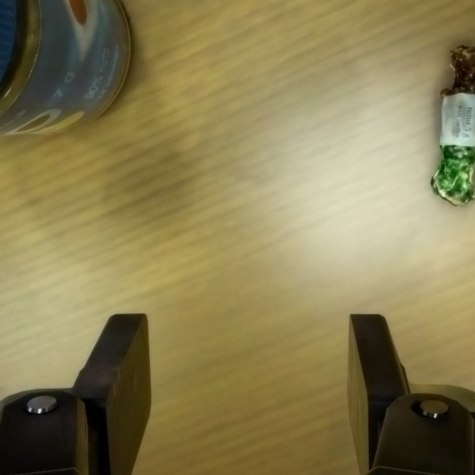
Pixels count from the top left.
If the jaws kept going straight ahead, would they pass within 3.2 centimetres of the spot at (x=315, y=3)? Answer yes or no.
=> no
Horizontal and vertical move so the jaws point at the spot at (x=184, y=394)?
=> left by 3.9 centimetres; down by 9.4 centimetres
